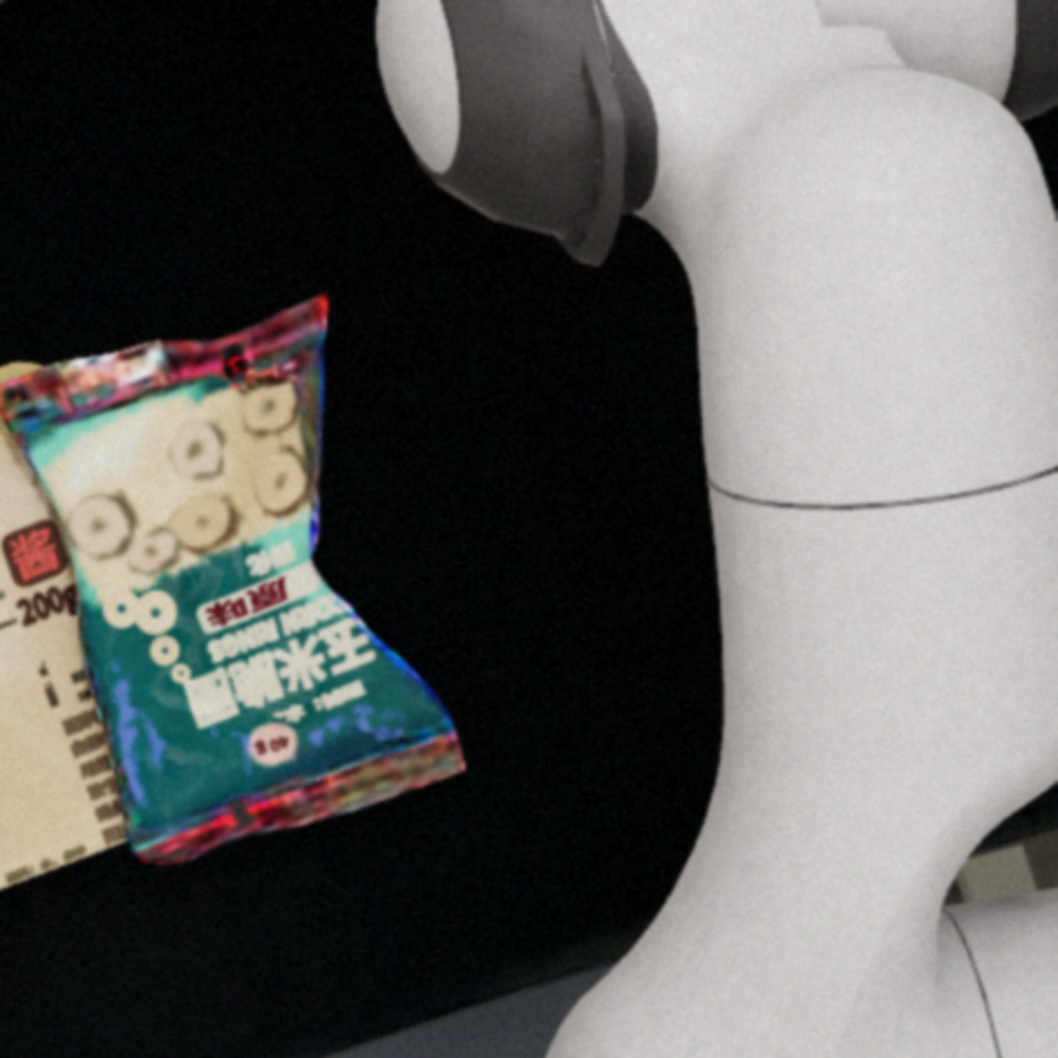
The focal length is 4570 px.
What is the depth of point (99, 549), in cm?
166.9
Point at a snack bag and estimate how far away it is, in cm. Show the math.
Pixel: (150, 520)
Opposite edges: (158, 340), (304, 822)
Size in the image = √((304 - 158)² + (822 - 340)²) = 504 px
Real size ≈ 19.0 cm
Distance from the camera = focal length × real size / size in the image = 4570 × 19.0 / 504 = 172.3 cm
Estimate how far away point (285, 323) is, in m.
1.716
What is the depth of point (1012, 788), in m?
1.263
